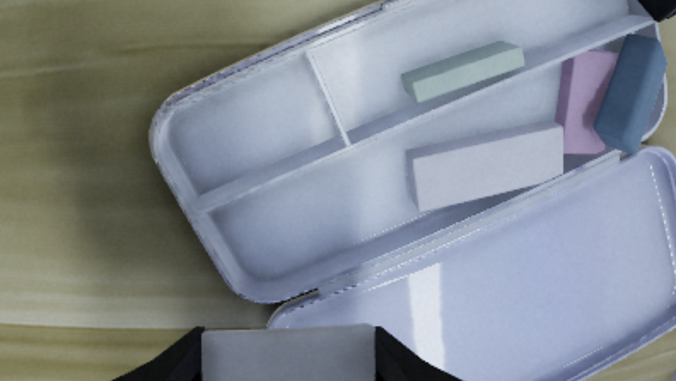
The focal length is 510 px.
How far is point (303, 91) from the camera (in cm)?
17.7
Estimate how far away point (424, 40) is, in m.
0.171
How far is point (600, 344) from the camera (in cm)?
20.4
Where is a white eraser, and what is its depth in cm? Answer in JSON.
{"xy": [332, 351], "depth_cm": 14.0}
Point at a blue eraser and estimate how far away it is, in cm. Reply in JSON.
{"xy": [634, 77], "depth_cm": 15.7}
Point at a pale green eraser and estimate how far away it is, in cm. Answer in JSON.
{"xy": [437, 84], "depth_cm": 16.1}
